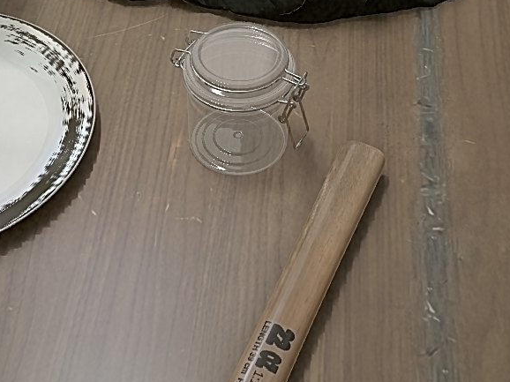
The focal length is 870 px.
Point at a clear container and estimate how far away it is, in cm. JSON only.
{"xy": [233, 58], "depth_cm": 61.0}
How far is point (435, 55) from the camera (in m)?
0.740
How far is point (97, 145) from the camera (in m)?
0.678
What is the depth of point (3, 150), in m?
0.672
